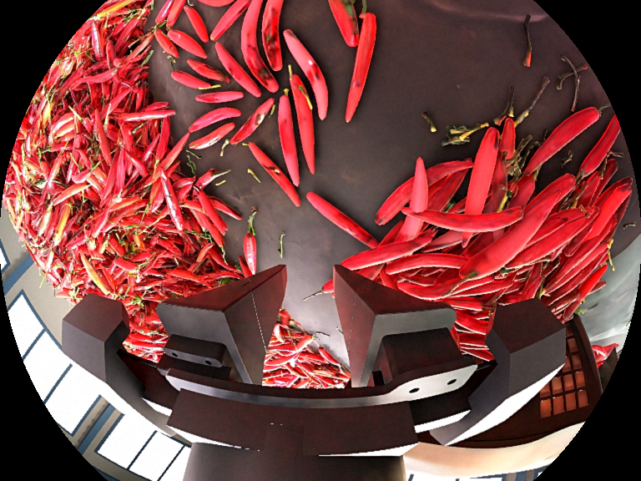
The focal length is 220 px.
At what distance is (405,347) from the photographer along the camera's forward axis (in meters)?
0.055

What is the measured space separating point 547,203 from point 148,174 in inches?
21.95

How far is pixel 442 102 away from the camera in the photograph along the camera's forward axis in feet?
0.502

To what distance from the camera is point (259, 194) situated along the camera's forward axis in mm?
317

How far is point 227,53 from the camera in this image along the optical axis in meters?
0.188

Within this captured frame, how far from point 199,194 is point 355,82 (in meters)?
0.301

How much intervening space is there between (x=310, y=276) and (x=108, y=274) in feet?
1.435

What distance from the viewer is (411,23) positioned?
118 mm

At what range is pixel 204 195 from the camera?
0.340m

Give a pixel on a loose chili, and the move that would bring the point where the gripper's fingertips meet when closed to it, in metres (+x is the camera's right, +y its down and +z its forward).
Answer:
[356, 84], offset (0.040, -0.161, 0.035)

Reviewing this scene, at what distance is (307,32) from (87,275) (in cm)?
58.6

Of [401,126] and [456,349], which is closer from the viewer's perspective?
[456,349]

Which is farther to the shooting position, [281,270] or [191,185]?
[191,185]

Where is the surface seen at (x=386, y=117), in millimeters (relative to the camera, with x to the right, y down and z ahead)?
(64, -120, 186)

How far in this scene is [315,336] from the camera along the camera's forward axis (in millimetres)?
508

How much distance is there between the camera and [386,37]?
13.6 cm

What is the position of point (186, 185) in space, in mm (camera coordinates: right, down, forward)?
(-245, -100, 345)

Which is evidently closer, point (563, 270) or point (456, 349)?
point (456, 349)
